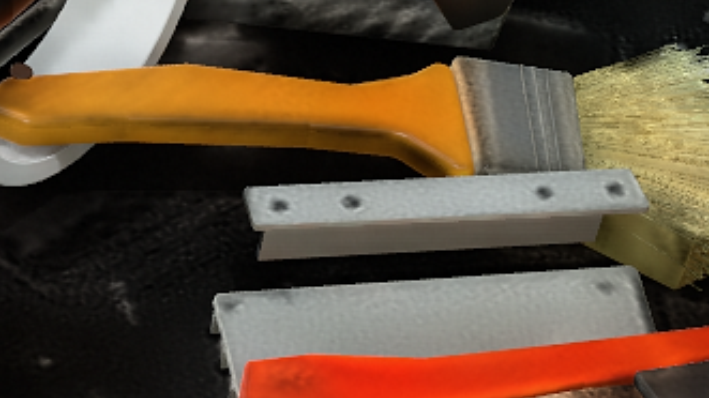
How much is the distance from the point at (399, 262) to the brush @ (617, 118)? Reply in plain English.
Close to 59 mm.

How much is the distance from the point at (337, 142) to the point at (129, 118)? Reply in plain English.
Close to 46 mm.

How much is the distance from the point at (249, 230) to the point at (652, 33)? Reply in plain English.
Close to 120 mm.

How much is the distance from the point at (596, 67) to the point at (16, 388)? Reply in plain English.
Close to 172 mm.

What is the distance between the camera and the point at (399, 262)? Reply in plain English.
I'd estimate 957 mm.

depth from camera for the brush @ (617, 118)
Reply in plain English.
It's roughly 969 mm from the lens.

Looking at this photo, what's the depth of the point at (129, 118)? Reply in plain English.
I'd estimate 939 mm.

